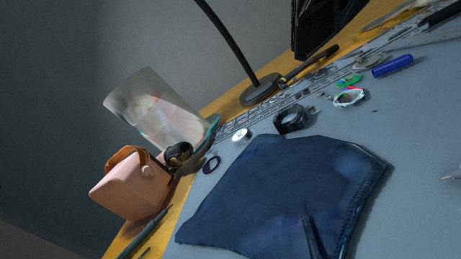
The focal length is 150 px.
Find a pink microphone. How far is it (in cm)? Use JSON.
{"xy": [173, 155], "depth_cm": 24.2}
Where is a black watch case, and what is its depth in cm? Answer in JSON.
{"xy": [289, 115], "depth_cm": 20.5}
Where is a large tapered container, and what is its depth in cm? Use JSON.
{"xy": [152, 104], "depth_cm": 28.0}
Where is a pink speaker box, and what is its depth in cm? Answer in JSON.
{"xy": [138, 196], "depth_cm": 20.8}
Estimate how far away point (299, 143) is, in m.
0.154
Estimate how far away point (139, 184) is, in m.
0.213
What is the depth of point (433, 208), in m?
0.074
